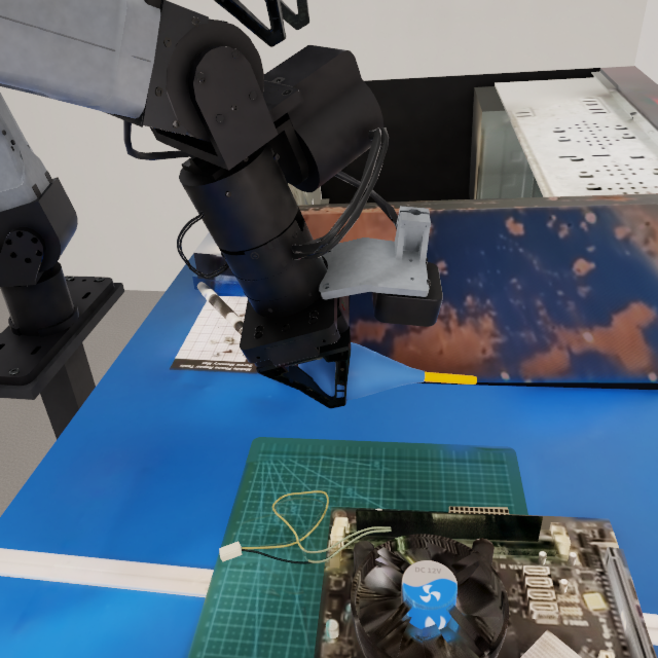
The precision screwdriver near (216, 301) appears at a camera distance of 72 centimeters.
As far as I can tell, the blue teardrop-shaped bulb near (364, 372) is 47 centimeters from the camera.
The z-distance from the camera to the spot at pixel (646, 275) is 51 centimeters.
The actual distance between the blue teardrop-shaped bulb near (364, 372) and the precision screwdriver near (216, 301) is close to 30 centimeters.
The Euclidean distance from the spot at pixel (69, 334) to the spot at pixel (178, 355) measures 12 centimeters.
In this image, the spot at pixel (3, 433) is behind the spot at pixel (235, 287) by roughly 91 centimeters.
From the camera's viewpoint, the closer of the spot at pixel (615, 76) and the spot at pixel (24, 4) is the spot at pixel (24, 4).
Measured in 3D, the distance from the spot at pixel (24, 4) to the spot at pixel (646, 275) is 46 centimeters.
